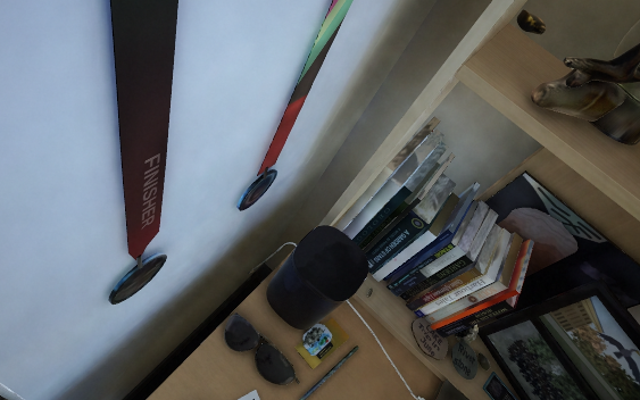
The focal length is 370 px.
Query: From the camera's point of view, is the pale book at <432, 266> more than 10 inches away? (yes/no)
Result: yes
Query: I want the one farther from the camera, point <550, 184> or the finisher medal at <140, 14>.
Result: point <550, 184>
Query: Depth reading at point <418, 267>? Report lengths in inches. Leave out the unit.
Result: 28
Query: Does the camera see point <587, 106> from a shorter distance than point <483, 243>? (yes/no)
Result: yes
Query: What's the 3D distance the finisher medal at <140, 14> to the pale book at <432, 266>? Report lengths in inches. Leave out the unit.
Result: 25
